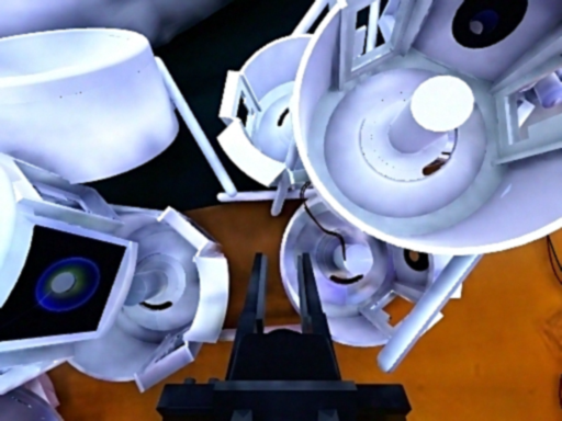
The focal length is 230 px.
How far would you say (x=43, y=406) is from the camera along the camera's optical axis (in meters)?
0.13

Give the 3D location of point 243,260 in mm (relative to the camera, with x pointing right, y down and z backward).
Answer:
(-31, 41, -188)

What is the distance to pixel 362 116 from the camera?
0.11 meters

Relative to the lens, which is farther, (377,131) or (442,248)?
(377,131)

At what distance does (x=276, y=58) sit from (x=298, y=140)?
12.5cm

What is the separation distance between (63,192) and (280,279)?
0.15m

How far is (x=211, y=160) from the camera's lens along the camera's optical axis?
151 mm

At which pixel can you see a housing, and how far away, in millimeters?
(375,186), 109 millimeters

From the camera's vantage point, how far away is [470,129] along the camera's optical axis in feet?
0.34

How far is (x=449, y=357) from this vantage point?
176 mm

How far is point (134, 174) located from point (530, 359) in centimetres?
35.7

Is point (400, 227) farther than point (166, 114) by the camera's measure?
No

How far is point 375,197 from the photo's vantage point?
11.1 centimetres

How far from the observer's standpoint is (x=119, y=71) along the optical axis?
4.27 inches

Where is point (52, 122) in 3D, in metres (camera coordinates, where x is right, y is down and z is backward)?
(-0.103, -0.040, -0.102)

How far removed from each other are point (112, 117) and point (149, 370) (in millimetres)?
138

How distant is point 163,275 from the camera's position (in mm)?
162

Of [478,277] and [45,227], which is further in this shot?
[478,277]
